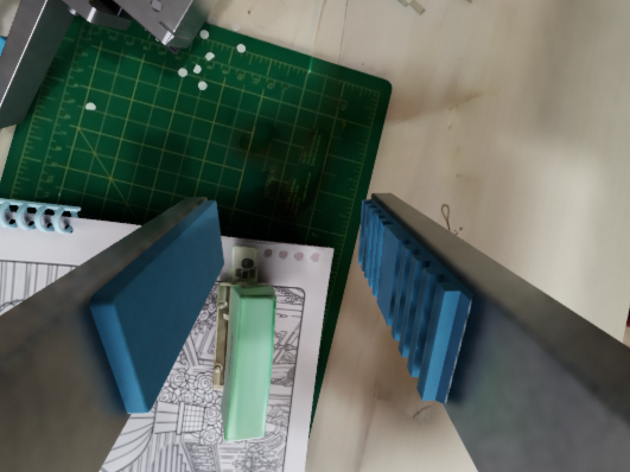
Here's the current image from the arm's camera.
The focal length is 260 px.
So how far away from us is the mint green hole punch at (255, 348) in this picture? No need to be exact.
12 cm
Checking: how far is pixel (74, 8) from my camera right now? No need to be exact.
10 cm
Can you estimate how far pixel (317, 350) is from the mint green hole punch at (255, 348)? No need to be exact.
6 cm
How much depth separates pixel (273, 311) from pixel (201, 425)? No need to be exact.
4 cm
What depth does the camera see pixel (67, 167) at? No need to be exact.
14 cm
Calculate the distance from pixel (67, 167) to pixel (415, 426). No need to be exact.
29 cm
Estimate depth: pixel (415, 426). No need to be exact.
20 cm
